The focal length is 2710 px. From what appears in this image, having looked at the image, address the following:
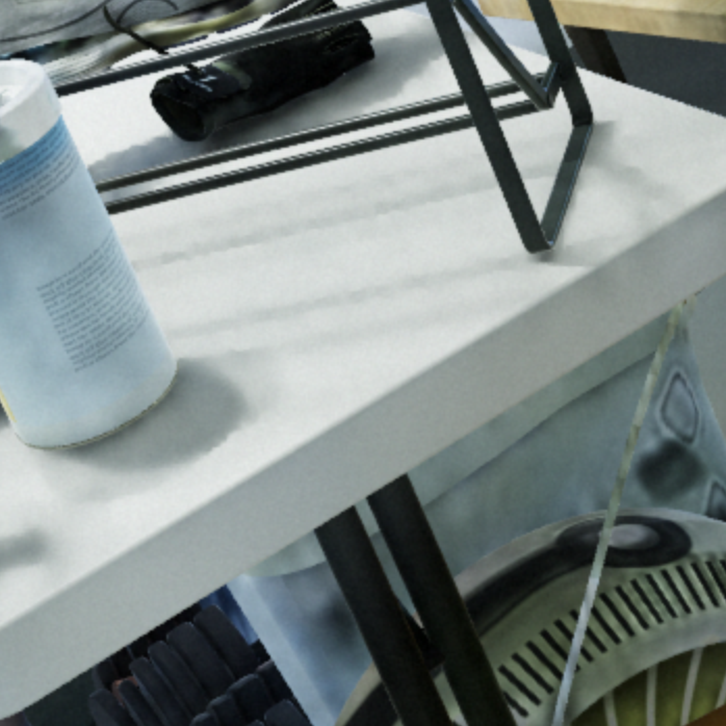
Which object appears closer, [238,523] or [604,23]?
[238,523]

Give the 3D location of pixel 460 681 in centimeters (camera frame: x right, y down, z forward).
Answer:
(6.2, 20.2, 173.5)

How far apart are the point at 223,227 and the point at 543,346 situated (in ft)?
1.079

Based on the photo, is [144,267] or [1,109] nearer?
[1,109]

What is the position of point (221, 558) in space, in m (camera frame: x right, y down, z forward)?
(-0.080, 0.110, 1.534)

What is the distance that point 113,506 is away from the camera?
1554 millimetres

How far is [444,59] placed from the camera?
1.957 meters

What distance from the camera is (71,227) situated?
1588mm

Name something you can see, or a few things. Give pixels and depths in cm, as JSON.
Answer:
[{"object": "wipes canister", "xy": [46, 327], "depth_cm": 159.8}]

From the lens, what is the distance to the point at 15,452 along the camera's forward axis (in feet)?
5.447

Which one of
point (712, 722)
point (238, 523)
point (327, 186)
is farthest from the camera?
point (327, 186)

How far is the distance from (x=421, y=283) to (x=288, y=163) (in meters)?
0.164

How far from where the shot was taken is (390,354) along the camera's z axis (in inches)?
62.64

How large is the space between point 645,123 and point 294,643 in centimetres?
57.9

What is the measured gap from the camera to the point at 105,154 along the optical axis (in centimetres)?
204.2

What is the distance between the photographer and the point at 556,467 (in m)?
2.124

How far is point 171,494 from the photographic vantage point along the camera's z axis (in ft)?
5.058

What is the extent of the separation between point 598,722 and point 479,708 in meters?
0.141
